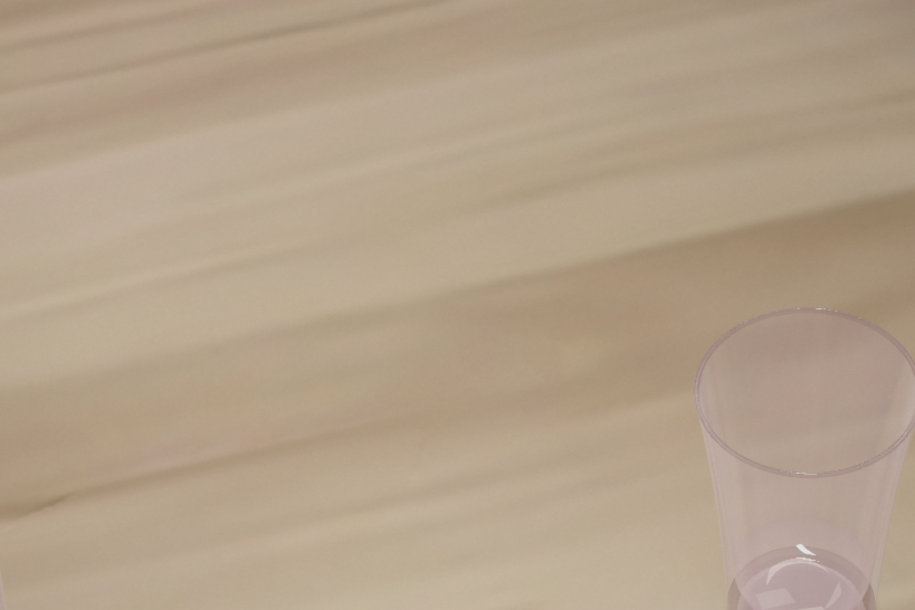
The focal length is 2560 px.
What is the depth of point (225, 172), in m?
0.50
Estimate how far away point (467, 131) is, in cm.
50.0
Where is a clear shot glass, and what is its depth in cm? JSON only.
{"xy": [798, 510], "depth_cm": 37.4}
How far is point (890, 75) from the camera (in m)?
0.50
